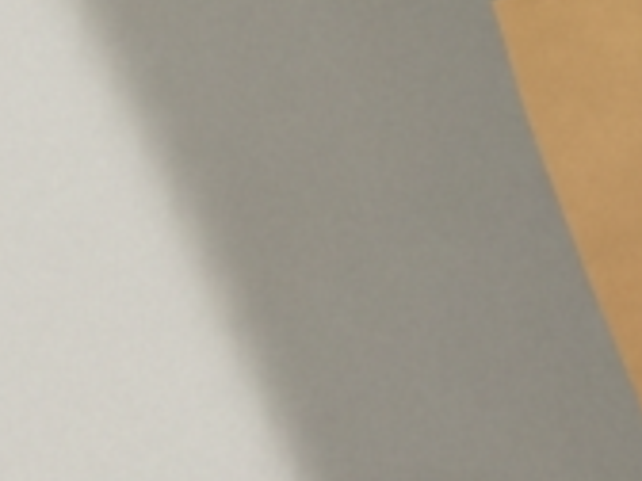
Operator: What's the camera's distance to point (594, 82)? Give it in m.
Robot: Its depth is about 0.117 metres.
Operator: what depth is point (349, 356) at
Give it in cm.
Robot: Roughly 24.1 centimetres from the viewpoint.
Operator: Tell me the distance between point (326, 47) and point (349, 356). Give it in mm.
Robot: That's roughly 46 millimetres.
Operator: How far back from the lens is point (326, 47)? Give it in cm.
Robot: Point (326, 47) sits about 22.2 centimetres away.
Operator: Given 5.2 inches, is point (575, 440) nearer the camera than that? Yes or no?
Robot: No
